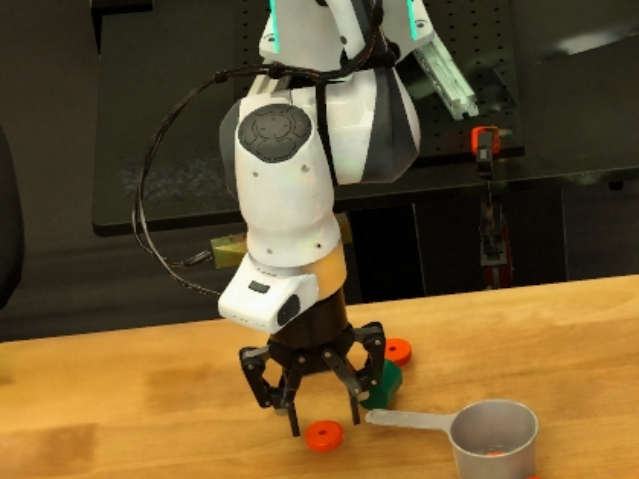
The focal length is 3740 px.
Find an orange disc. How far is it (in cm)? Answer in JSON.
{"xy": [322, 440], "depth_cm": 361.9}
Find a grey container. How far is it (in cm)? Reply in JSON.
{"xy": [470, 438], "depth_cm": 358.0}
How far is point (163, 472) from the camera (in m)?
3.616
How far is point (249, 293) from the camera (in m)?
3.470
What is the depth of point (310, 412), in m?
3.672
